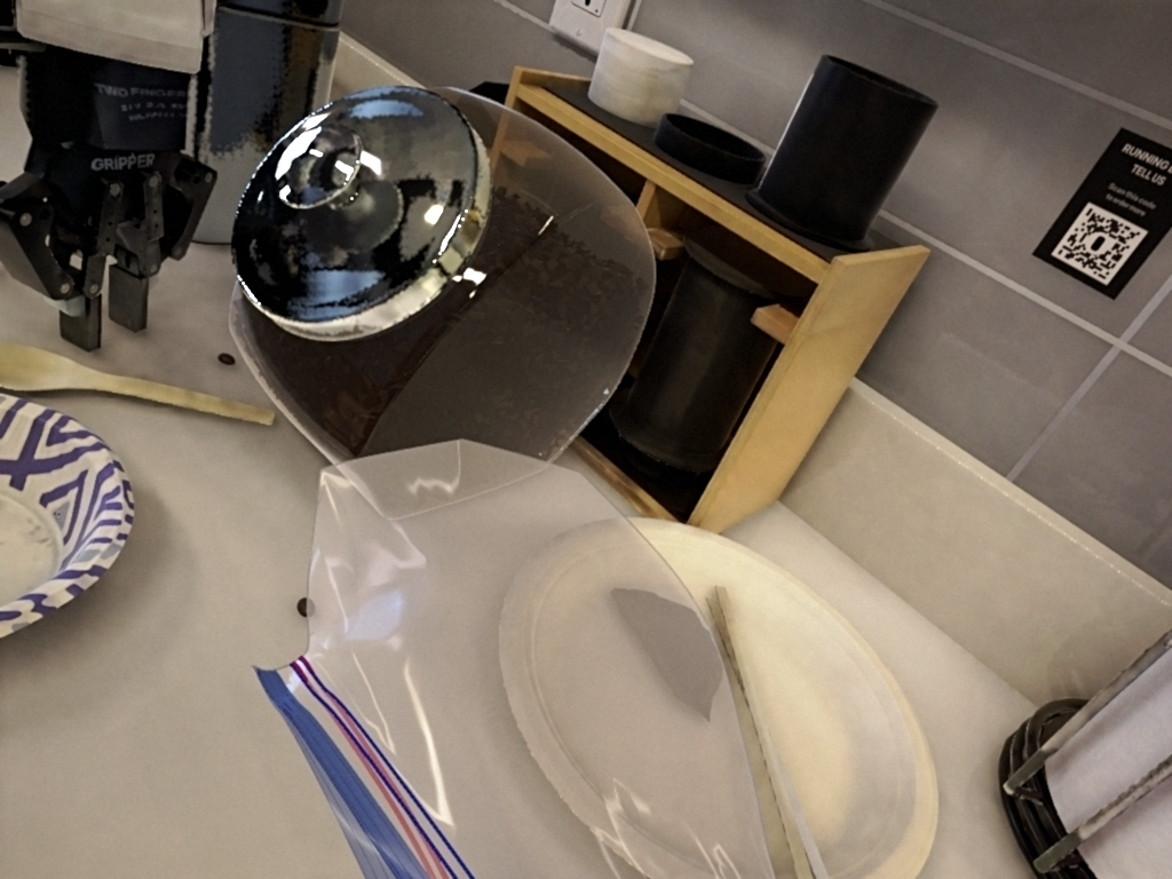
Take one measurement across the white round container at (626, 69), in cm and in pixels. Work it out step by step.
Real size ≈ 5.9 cm
Opposite edges: (596, 63), (682, 95)
Size in pixels = sqrt((682 - 596)^2 + (95 - 63)^2) = 92 px
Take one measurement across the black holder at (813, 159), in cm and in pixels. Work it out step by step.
Real size ≈ 6.6 cm
Opposite edges: (786, 129), (897, 181)
Size in pixels = sqrt((897 - 786)^2 + (181 - 129)^2) = 123 px
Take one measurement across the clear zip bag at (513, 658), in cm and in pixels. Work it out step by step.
Real size ≈ 19.7 cm
Opposite edges: (297, 658), (722, 658)
Size in pixels = 722 - 297 = 425 px
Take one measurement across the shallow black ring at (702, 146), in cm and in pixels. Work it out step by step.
Real size ≈ 6.9 cm
Opposite edges: (656, 127), (760, 171)
Size in pixels = sqrt((760 - 656)^2 + (171 - 127)^2) = 113 px
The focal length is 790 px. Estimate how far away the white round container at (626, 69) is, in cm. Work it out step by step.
Distance from the camera = focal length * real size / size in pixels = 790 * 5.9 / 92 = 50.7 cm
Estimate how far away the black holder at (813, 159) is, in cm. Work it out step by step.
Distance from the camera = focal length * real size / size in pixels = 790 * 6.6 / 123 = 42.4 cm
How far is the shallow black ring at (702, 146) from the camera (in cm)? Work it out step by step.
Distance from the camera = focal length * real size / size in pixels = 790 * 6.9 / 113 = 48.2 cm
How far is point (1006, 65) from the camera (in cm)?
45.0
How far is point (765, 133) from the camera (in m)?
0.551
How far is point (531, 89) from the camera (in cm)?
50.0
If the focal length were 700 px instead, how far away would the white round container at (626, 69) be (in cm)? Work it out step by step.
Distance from the camera = focal length * real size / size in pixels = 700 * 5.9 / 92 = 44.9 cm
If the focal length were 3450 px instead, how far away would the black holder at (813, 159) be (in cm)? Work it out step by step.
Distance from the camera = focal length * real size / size in pixels = 3450 * 6.6 / 123 = 185.1 cm
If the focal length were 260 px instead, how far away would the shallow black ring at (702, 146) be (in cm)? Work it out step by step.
Distance from the camera = focal length * real size / size in pixels = 260 * 6.9 / 113 = 15.9 cm
